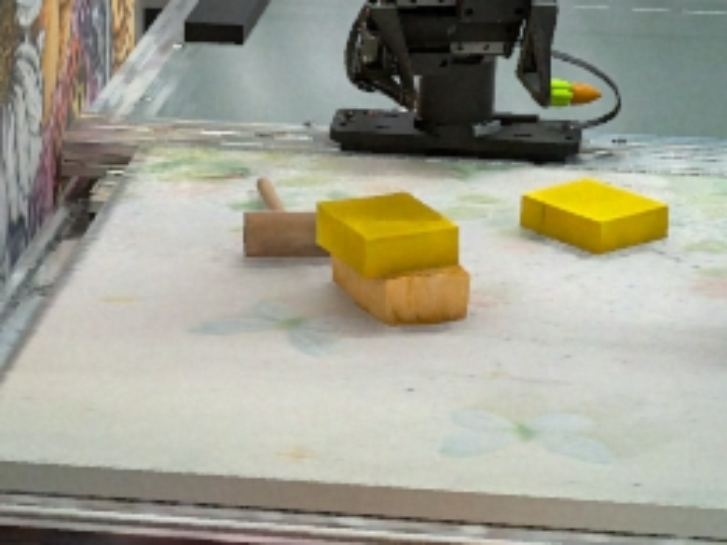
Input: what depth is the spot at column 241, row 18 at
(in m)
Output: 2.8 m
Input: Depth of the wooden mallet near column 267, row 230 from the viewer? (in m)
Output: 2.2 m
Input: Along the viewing direction, how far away is the spot at column 82, row 264? (in m)
Output: 2.2 m
Input: Camera-to-orange cleaning sponge near column 412, row 306 range? (in m)
Output: 2.1 m
Input: Is distance camera to the yellow cleaning sponge near column 387, row 219 smaller than 3 m? (Y/N)
Output: Y
Input: Which has the lower depth value, the spot at column 418, row 518 or the spot at column 79, row 132?
Output: The spot at column 418, row 518
Input: how far away is the spot at column 585, row 518 from the camera in this shot
(in m)
Output: 1.8 m
Input: From where this photo was taken, how far away is the spot at column 708, row 501? (in m)
Output: 1.8 m
